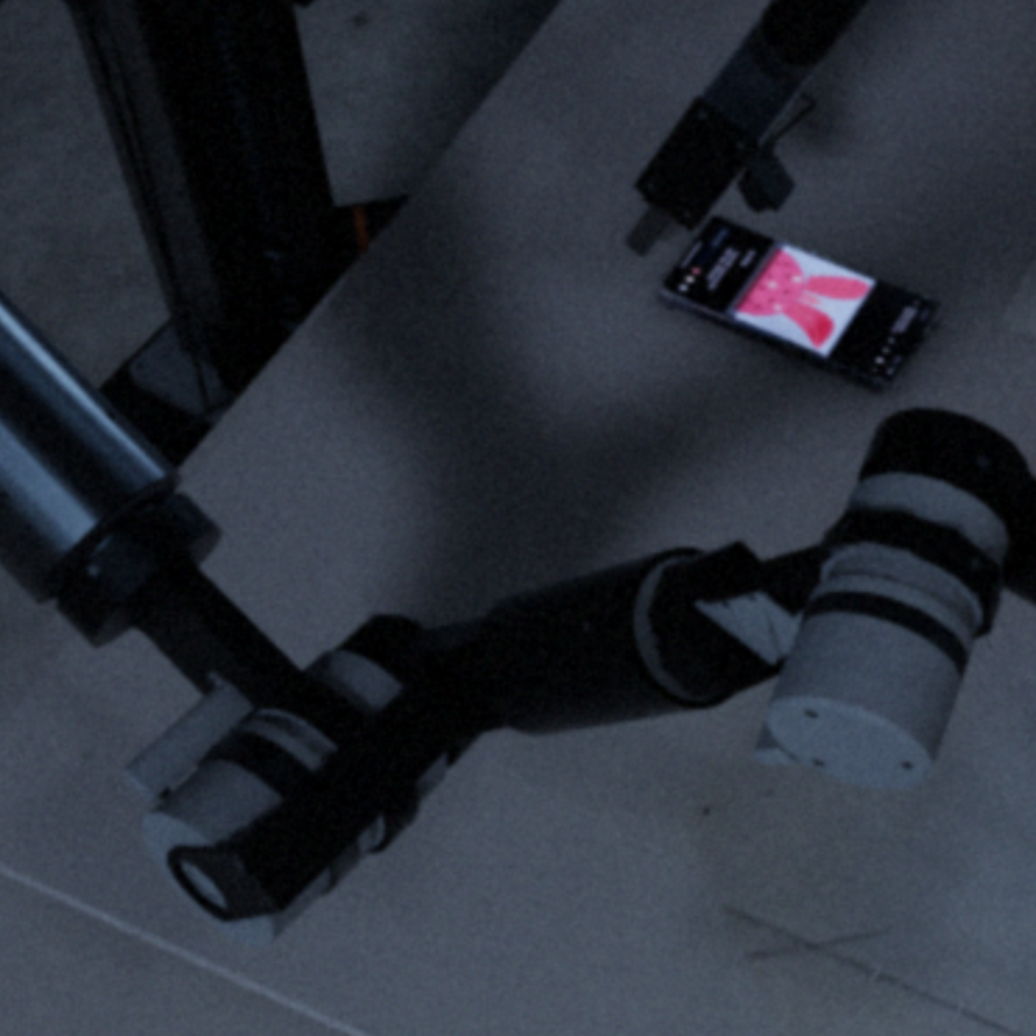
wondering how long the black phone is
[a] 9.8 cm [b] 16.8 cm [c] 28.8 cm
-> [b]
